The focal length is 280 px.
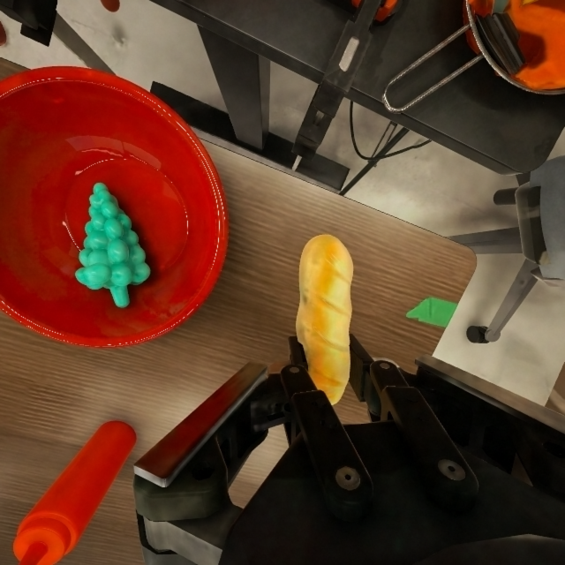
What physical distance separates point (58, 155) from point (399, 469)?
0.25 m

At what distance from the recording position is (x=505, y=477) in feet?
0.24

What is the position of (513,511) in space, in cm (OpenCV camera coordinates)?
(5.3, 5.3, 6.4)

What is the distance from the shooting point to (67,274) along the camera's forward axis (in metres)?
0.20

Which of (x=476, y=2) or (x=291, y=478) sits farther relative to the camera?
(x=476, y=2)

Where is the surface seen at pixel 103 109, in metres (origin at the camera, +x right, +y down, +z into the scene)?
(-0.107, -0.104, 0.166)

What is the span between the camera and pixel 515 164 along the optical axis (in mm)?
219

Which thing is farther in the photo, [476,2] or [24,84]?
[476,2]

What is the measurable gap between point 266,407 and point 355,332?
15.2cm

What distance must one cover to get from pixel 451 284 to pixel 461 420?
0.17 meters

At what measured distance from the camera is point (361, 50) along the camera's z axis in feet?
0.51

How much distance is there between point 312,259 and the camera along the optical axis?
138mm

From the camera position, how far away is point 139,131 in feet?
0.59

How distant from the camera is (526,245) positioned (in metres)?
0.55

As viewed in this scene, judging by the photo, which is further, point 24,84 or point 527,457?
point 24,84

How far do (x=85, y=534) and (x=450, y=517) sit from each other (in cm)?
37.1

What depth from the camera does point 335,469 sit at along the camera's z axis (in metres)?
0.07
